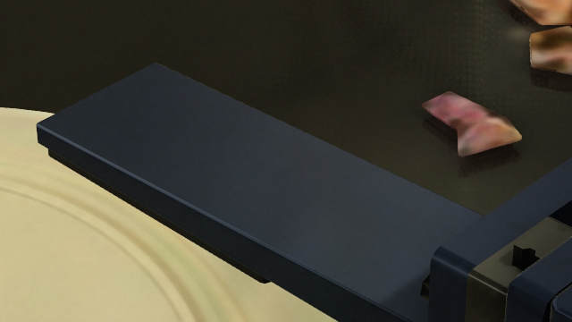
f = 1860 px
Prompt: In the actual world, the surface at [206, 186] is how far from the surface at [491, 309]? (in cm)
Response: 6.6 centimeters.

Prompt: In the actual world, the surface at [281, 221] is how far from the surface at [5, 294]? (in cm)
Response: 22.9 centimeters.

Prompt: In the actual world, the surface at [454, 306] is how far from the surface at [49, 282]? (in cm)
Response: 26.9 centimeters.

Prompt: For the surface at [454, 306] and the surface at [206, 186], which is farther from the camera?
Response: The surface at [206, 186].

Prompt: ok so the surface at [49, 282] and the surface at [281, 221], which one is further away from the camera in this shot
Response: The surface at [49, 282].

